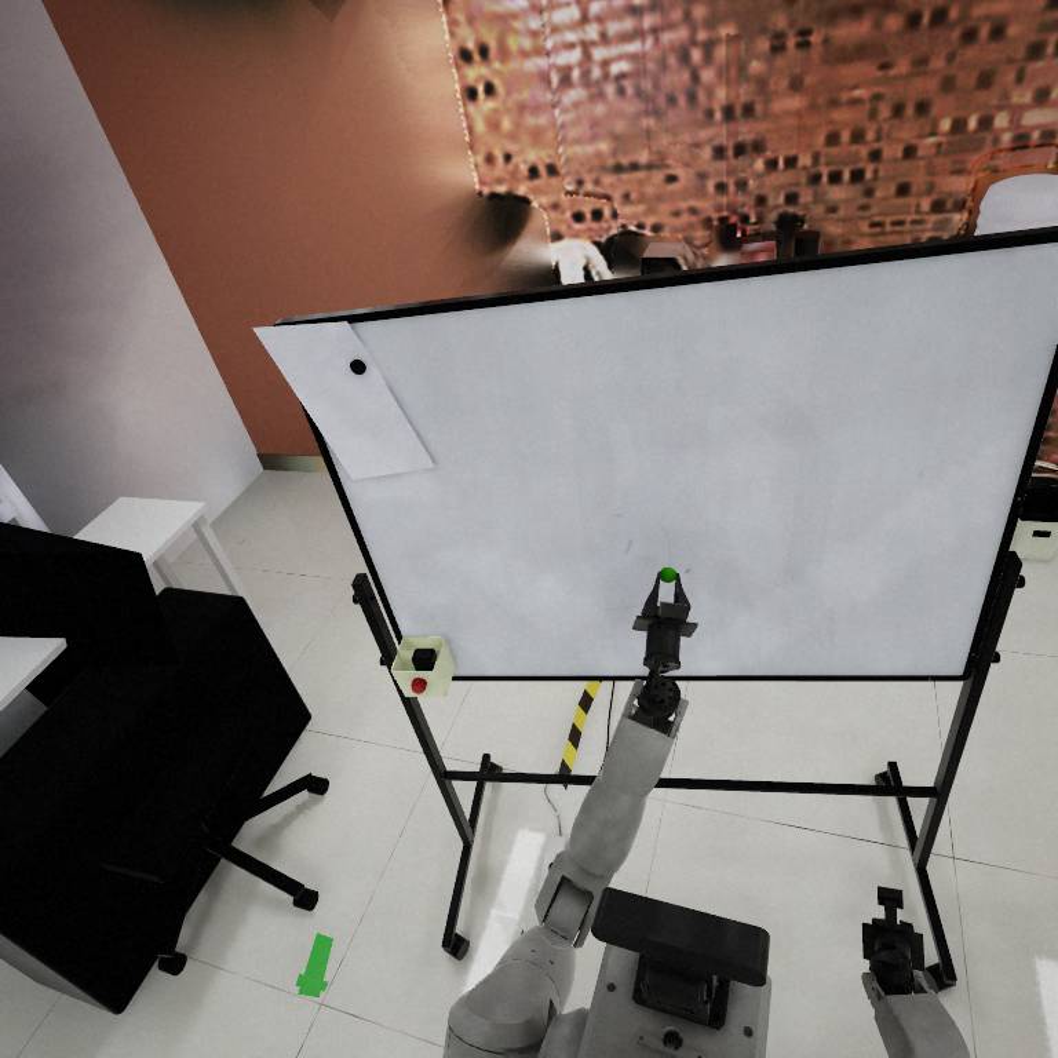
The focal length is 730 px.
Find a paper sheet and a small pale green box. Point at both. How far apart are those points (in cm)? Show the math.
Paper sheet: at (317, 374), depth ≈ 123.9 cm
Small pale green box: at (404, 666), depth ≈ 163.6 cm
Gap across the image ≈ 57.7 cm
Depth gap = 163.6 − 123.9 = 39.7 cm
Straight-line distance = √(gap across the image² + depth gap²) = √(57.7² + 39.7²) = 70.0 cm
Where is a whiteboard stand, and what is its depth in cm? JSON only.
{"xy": [885, 526], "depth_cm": 127.8}
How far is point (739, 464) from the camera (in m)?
1.241
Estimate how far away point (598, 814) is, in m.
1.203
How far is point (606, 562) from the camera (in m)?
1.422
